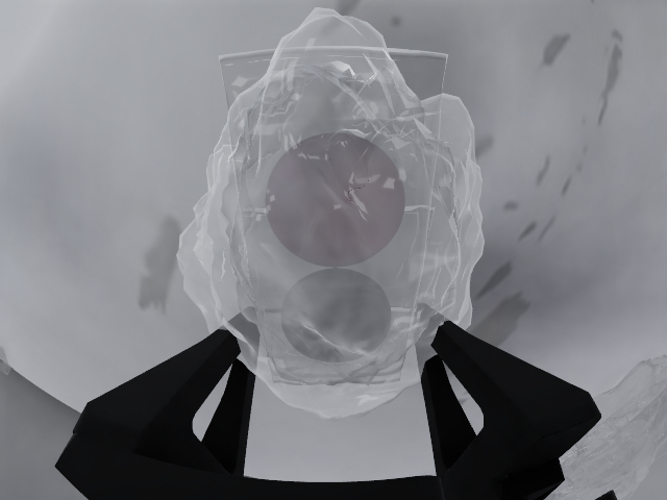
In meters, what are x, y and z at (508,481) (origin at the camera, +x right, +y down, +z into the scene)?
(0.039, 0.052, 0.045)

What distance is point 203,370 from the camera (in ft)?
0.218

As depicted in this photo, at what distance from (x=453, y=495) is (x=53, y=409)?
372 mm

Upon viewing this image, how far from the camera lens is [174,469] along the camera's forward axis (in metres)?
0.035

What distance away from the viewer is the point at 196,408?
2.37 inches

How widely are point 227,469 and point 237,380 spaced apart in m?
0.033

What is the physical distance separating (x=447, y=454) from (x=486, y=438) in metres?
0.034

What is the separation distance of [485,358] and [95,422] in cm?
8.8

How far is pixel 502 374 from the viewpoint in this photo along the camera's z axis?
5.7 centimetres

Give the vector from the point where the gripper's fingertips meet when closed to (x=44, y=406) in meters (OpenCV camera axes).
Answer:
(-0.313, 0.142, 0.068)

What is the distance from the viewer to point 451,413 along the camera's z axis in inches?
3.44

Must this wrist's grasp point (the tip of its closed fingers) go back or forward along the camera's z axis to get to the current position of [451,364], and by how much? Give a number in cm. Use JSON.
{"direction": "back", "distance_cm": 3.9}

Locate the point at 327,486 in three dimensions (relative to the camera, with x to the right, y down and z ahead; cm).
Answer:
(-0.1, 3.5, 3.5)

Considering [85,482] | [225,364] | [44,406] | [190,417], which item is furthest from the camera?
[44,406]

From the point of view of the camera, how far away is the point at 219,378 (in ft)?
0.246

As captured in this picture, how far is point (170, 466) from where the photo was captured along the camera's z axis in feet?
0.115

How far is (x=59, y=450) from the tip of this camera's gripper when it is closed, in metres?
0.328

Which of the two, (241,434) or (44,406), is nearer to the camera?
(241,434)

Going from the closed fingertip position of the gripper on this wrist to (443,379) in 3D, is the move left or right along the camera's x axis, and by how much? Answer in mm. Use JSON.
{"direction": "right", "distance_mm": 38}

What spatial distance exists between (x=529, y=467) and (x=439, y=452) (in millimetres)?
40

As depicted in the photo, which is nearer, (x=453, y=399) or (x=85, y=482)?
(x=85, y=482)

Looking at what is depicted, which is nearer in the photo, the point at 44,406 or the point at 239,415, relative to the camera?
the point at 239,415

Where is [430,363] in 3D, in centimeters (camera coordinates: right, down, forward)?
(3.5, 4.1, 10.0)

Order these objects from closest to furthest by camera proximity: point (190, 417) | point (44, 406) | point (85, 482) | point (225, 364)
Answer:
point (85, 482), point (190, 417), point (225, 364), point (44, 406)

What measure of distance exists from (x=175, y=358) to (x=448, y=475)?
0.289ft

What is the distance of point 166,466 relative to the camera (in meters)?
0.035

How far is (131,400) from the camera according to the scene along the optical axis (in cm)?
4.8
